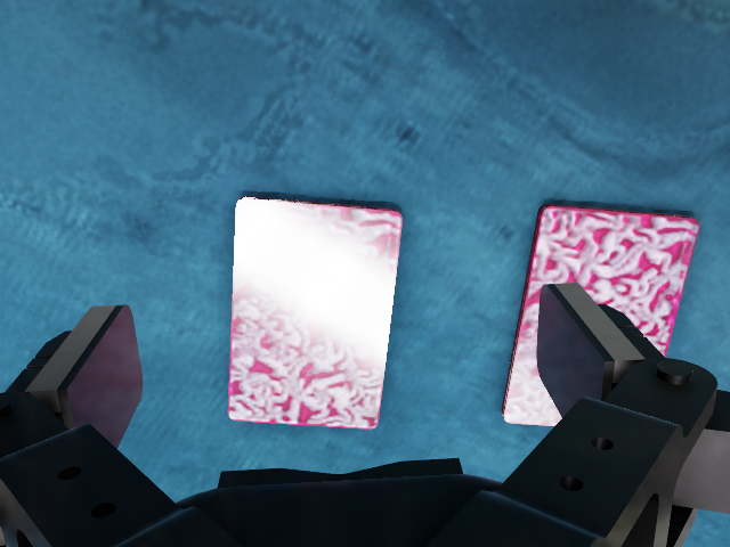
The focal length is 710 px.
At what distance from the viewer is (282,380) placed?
270mm

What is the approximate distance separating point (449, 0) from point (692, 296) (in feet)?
0.471

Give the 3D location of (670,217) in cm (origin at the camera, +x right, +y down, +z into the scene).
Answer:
(10.9, -2.0, 25.5)

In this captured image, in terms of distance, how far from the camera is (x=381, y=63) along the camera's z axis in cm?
23.8

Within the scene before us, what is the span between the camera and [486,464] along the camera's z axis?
0.961ft

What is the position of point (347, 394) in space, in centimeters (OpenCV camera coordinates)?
(-0.7, 4.7, 27.3)

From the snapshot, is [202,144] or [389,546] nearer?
[389,546]

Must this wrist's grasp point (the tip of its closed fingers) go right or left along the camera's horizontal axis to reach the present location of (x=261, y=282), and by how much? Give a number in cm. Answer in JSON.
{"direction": "left", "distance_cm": 3.1}

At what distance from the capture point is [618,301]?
10.43 inches

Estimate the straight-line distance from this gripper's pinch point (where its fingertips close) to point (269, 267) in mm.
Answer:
103

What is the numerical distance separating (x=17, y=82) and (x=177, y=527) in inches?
8.34

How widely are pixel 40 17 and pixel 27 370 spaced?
0.150 meters

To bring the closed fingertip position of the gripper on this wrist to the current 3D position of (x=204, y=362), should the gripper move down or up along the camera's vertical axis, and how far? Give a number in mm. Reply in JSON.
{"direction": "down", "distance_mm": 23}

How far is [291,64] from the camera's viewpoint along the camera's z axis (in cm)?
23.7

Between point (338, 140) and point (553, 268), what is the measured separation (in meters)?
0.091

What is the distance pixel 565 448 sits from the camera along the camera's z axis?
8.2 cm

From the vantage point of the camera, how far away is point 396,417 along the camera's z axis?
0.931 feet

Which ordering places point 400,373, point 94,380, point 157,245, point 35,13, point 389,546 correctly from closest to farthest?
point 389,546
point 94,380
point 35,13
point 157,245
point 400,373

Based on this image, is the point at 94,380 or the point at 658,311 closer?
the point at 94,380

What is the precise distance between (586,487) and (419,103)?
7.31 inches

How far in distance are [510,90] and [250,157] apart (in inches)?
3.63

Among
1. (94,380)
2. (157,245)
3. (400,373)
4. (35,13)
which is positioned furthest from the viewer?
(400,373)

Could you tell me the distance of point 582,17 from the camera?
236 millimetres

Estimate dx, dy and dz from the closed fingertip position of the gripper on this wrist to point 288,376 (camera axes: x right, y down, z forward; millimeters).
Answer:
(-23, 28, 113)

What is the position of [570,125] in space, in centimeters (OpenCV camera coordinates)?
(7.2, -5.1, 24.8)

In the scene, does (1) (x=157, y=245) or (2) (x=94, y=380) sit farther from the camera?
(1) (x=157, y=245)

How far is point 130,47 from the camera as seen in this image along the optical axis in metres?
0.233
